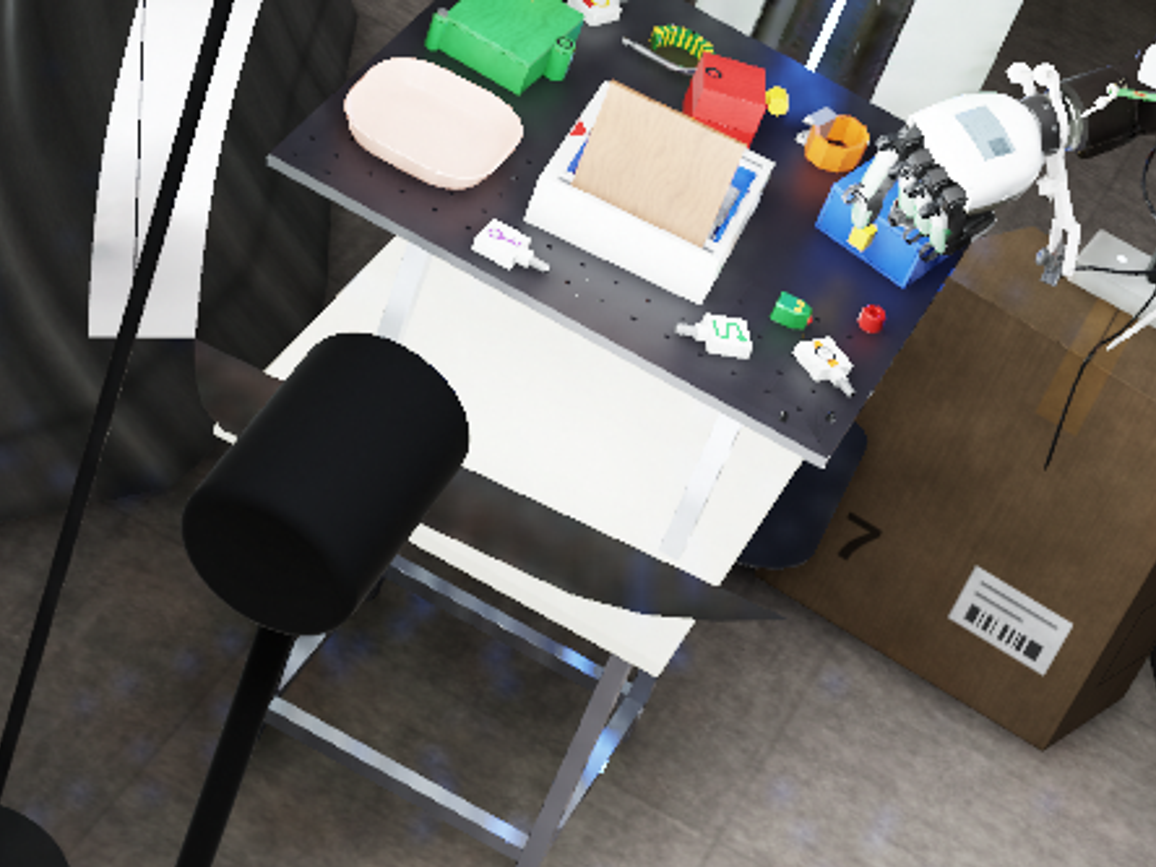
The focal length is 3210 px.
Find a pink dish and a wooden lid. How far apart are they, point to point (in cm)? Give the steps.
Pink dish: pixel (438, 144), depth ≈ 260.2 cm
Wooden lid: pixel (662, 152), depth ≈ 251.4 cm
Difference in the image plane ≈ 18.8 cm
Depth difference = 260.2 − 251.4 = 8.8 cm
Total distance = √(difference in the image plane² + depth difference²) = √(18.8² + 8.8²) = 20.8 cm
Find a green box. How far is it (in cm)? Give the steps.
Position in the image: (509, 53)
Edge pixels: (426, 46), (575, 46)
Span in the image = 575 − 426 = 149 px
Physical span ≈ 12.4 cm
Distance from the camera = focal length × physical span ÷ span in the image = 3210 × 12.4 ÷ 149 = 267.1 cm
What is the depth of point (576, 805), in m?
3.12
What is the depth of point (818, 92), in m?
2.87
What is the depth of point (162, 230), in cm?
236.4
